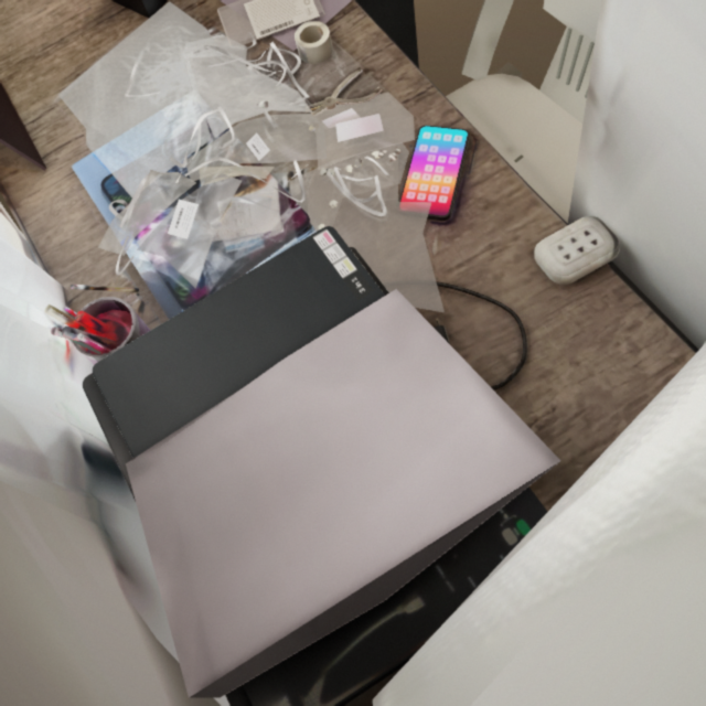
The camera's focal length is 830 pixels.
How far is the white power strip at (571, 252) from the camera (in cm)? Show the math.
True size ≈ 9.6 cm
Edge pixels: (542, 269), (611, 231)
Size in pixels = √((611 − 542)² + (269 − 231)²) = 79 px
Distance from the camera = focal length × true size ÷ size in pixels = 830 × 9.6 ÷ 79 = 100.9 cm
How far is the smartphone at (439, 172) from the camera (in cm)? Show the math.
True size ≈ 7.2 cm
Edge pixels: (409, 165), (459, 177)
Size in pixels = √((459 − 409)² + (177 − 165)²) = 51 px
Distance from the camera = focal length × true size ÷ size in pixels = 830 × 7.2 ÷ 51 = 117.2 cm
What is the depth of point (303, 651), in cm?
72.4
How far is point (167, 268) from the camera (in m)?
1.103
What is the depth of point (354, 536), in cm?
75.1
